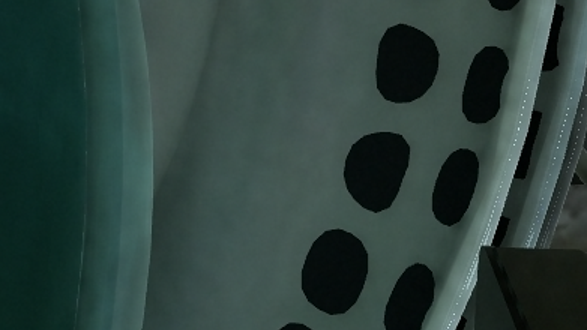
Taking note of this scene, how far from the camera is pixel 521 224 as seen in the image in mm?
151

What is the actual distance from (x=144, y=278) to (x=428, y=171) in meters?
0.044

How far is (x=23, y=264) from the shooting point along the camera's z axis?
5.78 inches

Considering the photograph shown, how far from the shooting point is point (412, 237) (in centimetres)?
13.6

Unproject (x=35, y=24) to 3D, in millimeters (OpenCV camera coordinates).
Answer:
(-28, -15, 143)

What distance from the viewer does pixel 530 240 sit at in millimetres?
152

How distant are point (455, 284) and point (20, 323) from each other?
0.048m

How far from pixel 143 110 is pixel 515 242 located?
0.068 meters

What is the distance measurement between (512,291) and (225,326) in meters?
0.076

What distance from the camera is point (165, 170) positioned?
0.508 ft

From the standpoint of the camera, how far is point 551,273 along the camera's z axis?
0.074 metres

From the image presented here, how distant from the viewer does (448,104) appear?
0.444ft

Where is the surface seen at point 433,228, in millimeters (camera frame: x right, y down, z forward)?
(14, 6, 134)

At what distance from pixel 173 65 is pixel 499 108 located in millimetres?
43

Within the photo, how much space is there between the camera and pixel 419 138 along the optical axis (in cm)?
13.7

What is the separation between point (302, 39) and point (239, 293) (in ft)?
0.094

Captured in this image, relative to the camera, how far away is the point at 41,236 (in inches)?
5.68

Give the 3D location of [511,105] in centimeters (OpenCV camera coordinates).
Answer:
(2.1, -0.6, 13.1)
